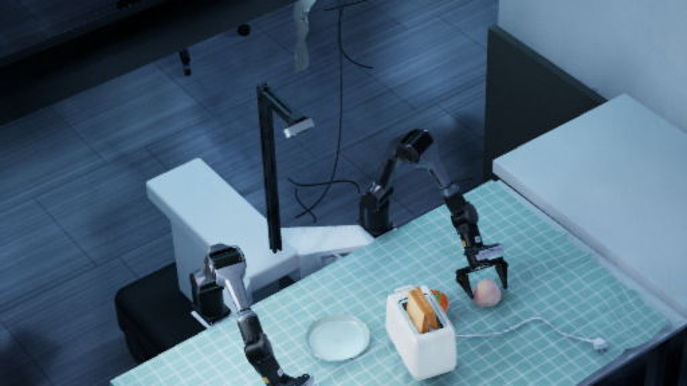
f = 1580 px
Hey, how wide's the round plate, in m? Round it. roughly 0.2 m
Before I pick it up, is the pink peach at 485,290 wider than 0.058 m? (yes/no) yes
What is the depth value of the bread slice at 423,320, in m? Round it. roughly 4.2 m
